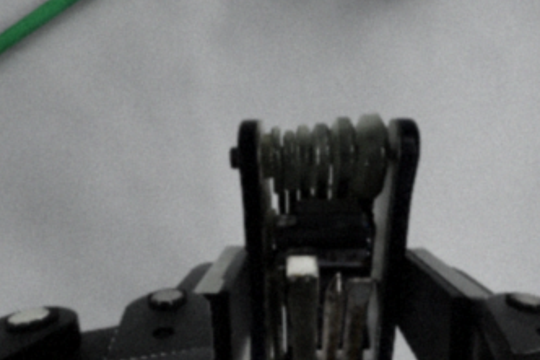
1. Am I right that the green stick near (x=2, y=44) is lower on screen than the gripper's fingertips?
no
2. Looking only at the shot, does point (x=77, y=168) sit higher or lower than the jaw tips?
higher
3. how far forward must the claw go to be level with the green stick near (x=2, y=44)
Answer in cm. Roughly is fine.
13 cm
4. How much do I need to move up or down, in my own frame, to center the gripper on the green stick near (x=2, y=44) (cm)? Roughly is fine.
up by 10 cm
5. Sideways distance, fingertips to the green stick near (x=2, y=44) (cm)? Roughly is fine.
left by 18 cm
